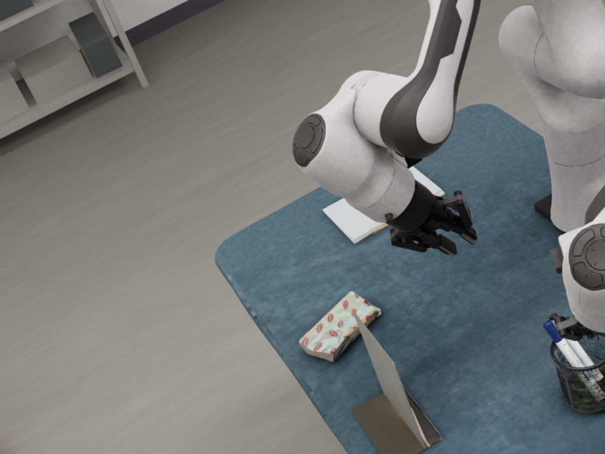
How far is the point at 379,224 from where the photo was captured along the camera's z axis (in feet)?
6.64

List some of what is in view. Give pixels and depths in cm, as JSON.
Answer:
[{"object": "black pen cup", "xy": [574, 388], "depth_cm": 149.8}, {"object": "blue capped white marker", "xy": [565, 346], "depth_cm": 150.6}, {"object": "metal stand", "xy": [394, 436], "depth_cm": 160.2}, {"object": "patterned wrapped package", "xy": [340, 329], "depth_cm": 178.8}]

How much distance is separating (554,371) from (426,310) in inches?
10.78

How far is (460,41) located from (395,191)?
0.721ft

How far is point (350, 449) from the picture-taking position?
1.61 metres

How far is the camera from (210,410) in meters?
2.87

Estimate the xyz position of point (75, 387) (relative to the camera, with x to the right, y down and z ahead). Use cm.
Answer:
(-68.7, 48.4, 312.6)

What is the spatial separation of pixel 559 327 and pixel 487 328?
1.363ft

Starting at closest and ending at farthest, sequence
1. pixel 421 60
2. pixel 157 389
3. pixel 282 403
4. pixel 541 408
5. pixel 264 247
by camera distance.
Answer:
pixel 421 60
pixel 541 408
pixel 264 247
pixel 282 403
pixel 157 389

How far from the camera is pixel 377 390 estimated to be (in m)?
1.69

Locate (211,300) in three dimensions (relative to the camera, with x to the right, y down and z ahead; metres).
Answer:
(-0.286, 0.231, 3.253)

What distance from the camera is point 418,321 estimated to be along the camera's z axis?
5.877ft

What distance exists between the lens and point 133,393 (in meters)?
3.02

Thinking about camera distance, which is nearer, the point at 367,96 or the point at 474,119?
the point at 367,96

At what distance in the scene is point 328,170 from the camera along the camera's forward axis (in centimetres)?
135.3

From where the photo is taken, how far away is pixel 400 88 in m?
1.32

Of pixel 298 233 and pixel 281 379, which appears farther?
pixel 281 379

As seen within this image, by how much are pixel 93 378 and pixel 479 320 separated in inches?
66.83
